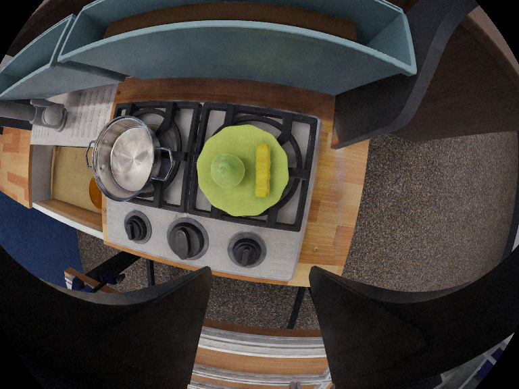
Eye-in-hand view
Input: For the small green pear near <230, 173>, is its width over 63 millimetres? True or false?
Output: False
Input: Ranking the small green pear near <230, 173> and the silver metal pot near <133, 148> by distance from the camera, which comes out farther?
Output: The silver metal pot
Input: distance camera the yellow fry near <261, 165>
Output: 0.194 metres
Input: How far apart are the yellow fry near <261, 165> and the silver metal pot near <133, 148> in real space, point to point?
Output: 0.161 metres
